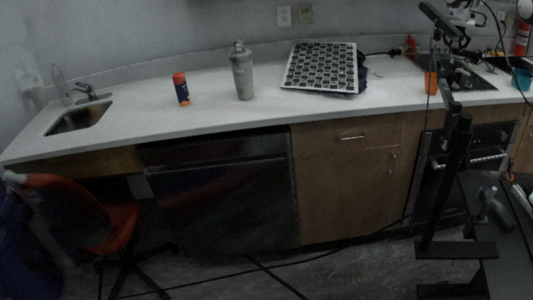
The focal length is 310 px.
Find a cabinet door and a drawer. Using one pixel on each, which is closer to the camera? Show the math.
Cabinet door: pixel (328, 195), depth ≈ 134.3 cm
Drawer: pixel (338, 135), depth ≈ 115.0 cm
Comparison: 115.0 < 134.3
Answer: drawer
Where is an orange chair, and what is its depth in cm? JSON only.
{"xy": [104, 230], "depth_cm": 102.9}
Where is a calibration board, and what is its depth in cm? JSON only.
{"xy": [318, 74], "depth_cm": 124.5}
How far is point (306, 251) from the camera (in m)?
1.63
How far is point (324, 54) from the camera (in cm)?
135.4
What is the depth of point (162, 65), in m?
1.48
